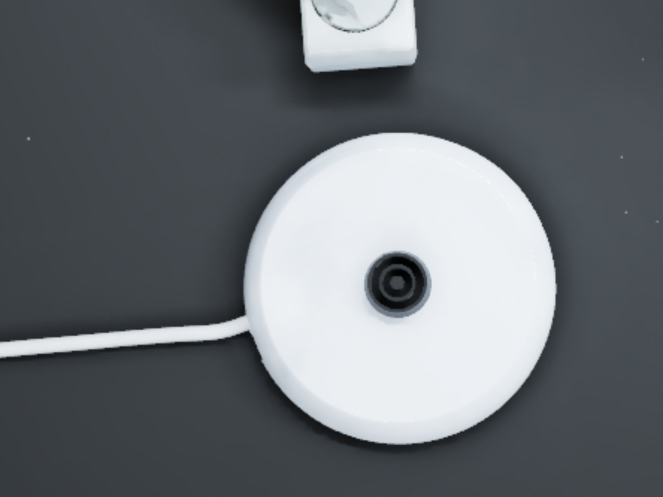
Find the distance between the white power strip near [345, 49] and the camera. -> Measured from the camera, the white power strip near [345, 49] is 0.910 m away.
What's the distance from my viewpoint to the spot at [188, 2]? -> From the viewpoint of this photo, the spot at [188, 2] is 0.958 m away.
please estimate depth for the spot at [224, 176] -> Along the camera's viewing axis, the spot at [224, 176] is 0.950 m out.
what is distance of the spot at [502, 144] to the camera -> From where the picture was taken, the spot at [502, 144] is about 0.944 m away.
